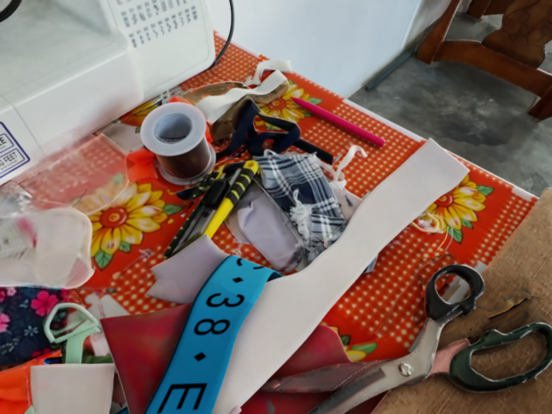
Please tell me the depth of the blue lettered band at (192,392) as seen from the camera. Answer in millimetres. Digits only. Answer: 228
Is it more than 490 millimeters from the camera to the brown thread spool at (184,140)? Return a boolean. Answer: False
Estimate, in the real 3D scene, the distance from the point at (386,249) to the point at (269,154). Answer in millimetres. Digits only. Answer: 150
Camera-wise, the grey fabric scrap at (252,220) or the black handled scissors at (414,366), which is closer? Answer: black handled scissors
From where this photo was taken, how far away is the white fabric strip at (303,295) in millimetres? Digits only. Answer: 282
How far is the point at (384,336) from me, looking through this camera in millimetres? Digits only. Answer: 302
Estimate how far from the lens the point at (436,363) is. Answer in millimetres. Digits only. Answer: 268
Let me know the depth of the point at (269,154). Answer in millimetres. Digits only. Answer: 384
